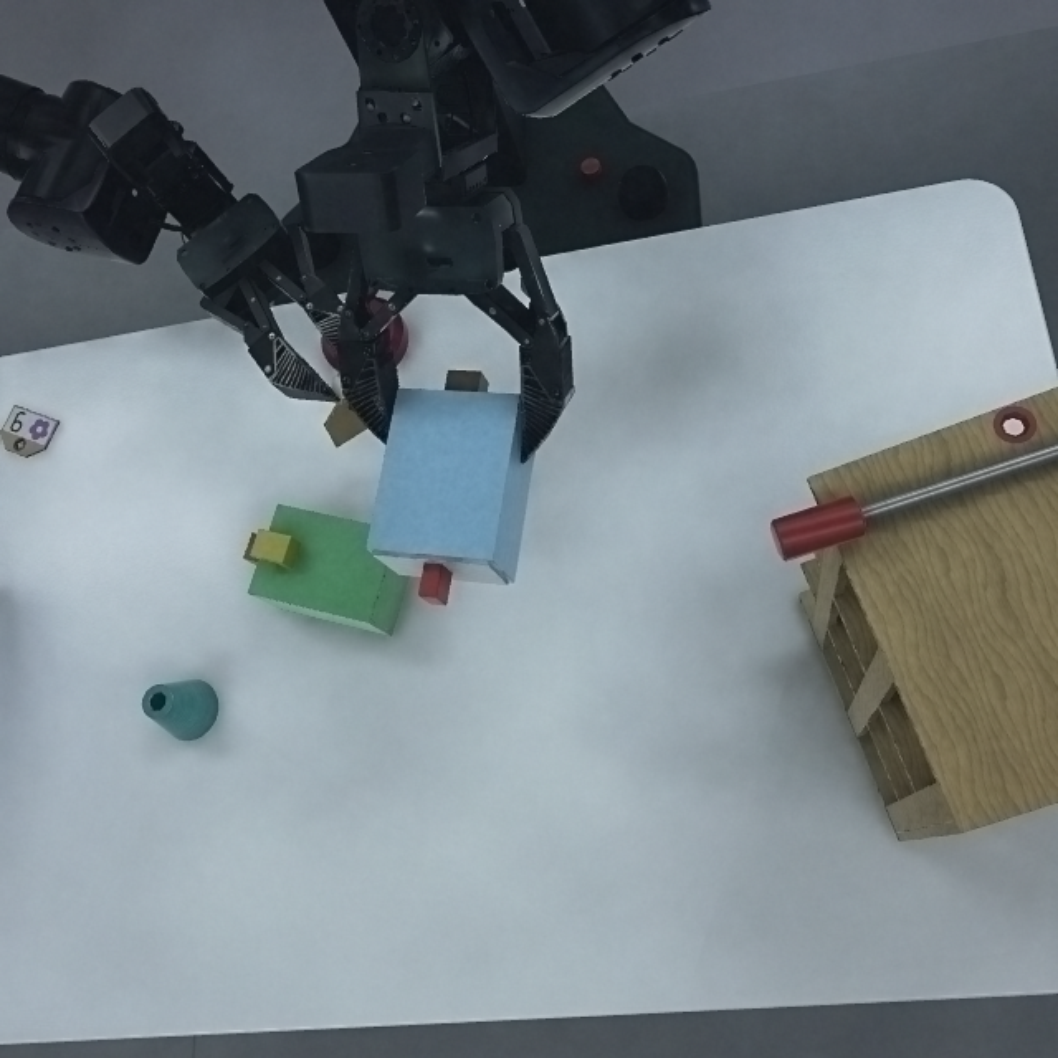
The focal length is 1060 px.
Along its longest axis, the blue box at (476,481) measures 14.7 cm.
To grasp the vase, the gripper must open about 5.9 cm.
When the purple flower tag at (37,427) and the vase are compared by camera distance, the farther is the purple flower tag.
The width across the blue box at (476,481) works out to 9.2 cm.
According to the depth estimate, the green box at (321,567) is 81.3 cm from the camera.
